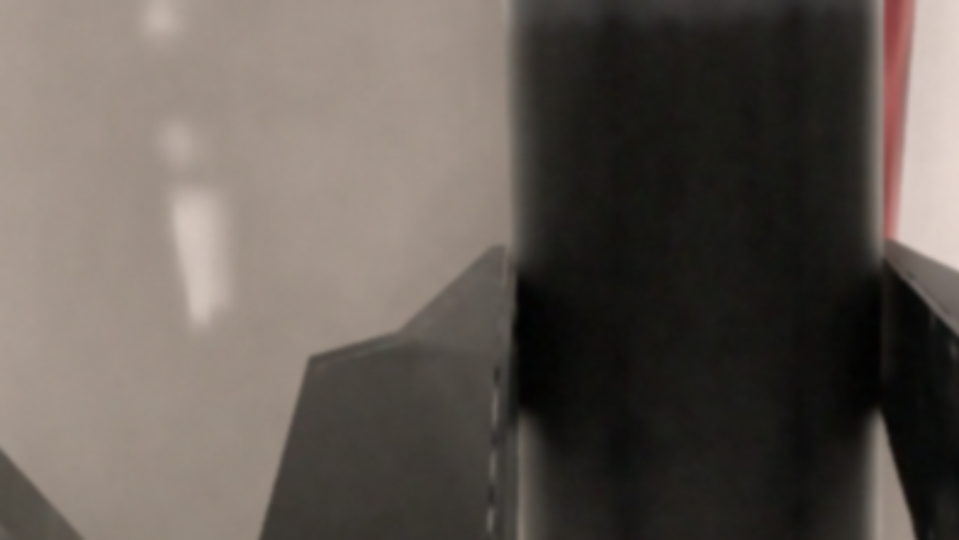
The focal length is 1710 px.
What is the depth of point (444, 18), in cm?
16.8
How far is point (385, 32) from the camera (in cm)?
16.9
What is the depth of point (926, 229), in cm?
16.9
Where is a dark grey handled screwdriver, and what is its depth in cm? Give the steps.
Location: (709, 110)
Edges: (511, 228), (882, 228)
Size in pixels = 882 - 511 = 371 px
True size ≈ 2.6 cm
Depth = focal length · true size / size in pixels = 1710 · 2.6 / 371 = 12.0 cm
